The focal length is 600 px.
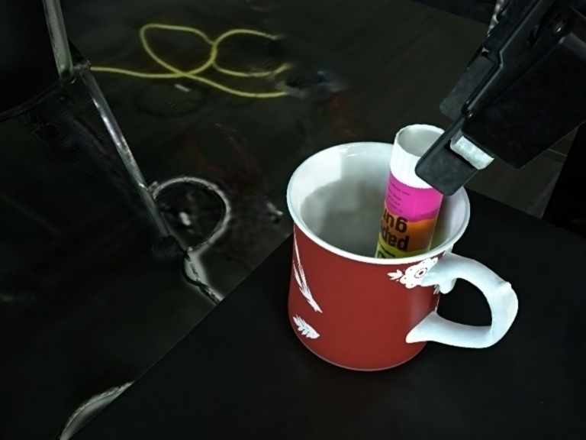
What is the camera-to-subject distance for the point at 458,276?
0.290 metres

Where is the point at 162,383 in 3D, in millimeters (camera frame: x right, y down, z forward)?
(-73, 92, 339)

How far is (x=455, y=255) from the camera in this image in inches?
11.80

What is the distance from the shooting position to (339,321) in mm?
324

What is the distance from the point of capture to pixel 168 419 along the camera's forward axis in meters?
0.323

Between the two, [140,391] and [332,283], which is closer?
[332,283]

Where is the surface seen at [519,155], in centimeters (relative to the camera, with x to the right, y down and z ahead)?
(8.4, -2.4, 22.3)

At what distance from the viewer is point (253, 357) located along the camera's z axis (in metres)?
0.353

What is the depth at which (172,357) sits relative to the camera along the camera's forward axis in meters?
0.352

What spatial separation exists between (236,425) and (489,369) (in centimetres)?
14.9

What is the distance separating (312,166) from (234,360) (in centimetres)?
12.1

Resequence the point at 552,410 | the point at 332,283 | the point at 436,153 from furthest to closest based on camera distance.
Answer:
the point at 552,410, the point at 332,283, the point at 436,153

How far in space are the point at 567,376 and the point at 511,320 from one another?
0.304 feet

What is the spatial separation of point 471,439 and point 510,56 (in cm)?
19.9

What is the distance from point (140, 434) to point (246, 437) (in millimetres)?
56

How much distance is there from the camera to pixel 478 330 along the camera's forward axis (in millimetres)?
308

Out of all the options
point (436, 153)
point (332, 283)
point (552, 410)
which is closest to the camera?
point (436, 153)

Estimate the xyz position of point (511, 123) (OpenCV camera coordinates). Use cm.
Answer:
(7.7, -3.4, 21.3)

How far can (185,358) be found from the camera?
0.351 metres

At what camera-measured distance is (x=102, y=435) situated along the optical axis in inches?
12.45

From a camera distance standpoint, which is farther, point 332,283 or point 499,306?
point 332,283

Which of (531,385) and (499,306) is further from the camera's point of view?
(531,385)
